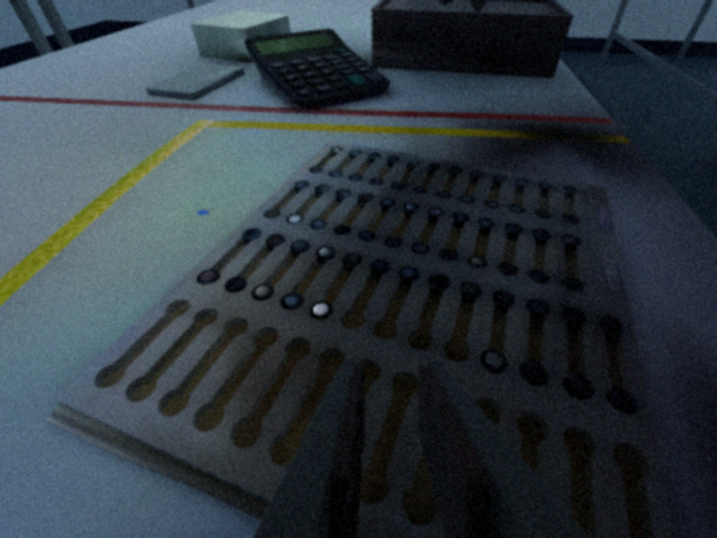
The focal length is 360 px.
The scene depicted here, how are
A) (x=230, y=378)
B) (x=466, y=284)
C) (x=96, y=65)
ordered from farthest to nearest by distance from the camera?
1. (x=96, y=65)
2. (x=466, y=284)
3. (x=230, y=378)

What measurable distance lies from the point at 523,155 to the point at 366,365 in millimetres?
233

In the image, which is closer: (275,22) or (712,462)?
(712,462)

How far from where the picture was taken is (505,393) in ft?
0.435

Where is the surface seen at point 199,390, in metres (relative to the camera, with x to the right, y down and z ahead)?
(-0.060, 0.046, 0.139)

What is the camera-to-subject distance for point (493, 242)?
0.646ft

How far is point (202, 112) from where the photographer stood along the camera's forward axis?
36.6 cm

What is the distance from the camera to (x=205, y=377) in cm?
14.3

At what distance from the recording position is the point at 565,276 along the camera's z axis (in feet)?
0.577

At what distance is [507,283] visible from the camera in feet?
0.571

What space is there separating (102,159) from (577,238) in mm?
350

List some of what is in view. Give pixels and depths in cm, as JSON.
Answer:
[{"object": "small dark disc", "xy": [631, 406], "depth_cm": 12.6}, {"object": "black calculator", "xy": [302, 61], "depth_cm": 40.6}]

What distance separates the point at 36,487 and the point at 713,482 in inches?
8.89

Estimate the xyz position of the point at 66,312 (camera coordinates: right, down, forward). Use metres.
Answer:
(-0.139, 0.021, 0.179)

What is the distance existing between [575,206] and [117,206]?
0.299 meters

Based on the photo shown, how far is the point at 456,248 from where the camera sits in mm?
202

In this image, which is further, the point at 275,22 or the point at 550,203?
the point at 275,22

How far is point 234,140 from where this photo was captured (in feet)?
1.038
